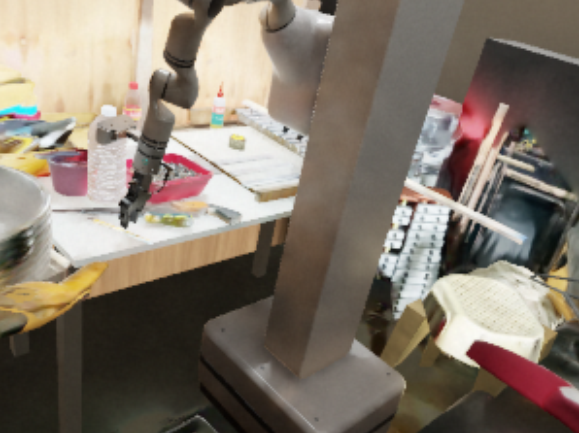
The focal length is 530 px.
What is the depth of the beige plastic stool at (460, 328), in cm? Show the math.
Actual size: about 45.9 cm
Opposite edges: (402, 311), (547, 354)
Apparent size = sqrt((547 - 402)^2 + (354 - 311)^2) = 151 px
Distance = focal length * actual size / apparent size = 530 * 45.9 / 151 = 161.1 cm
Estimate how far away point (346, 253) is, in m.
1.28
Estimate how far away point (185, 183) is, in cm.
136.9
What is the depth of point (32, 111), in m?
1.42
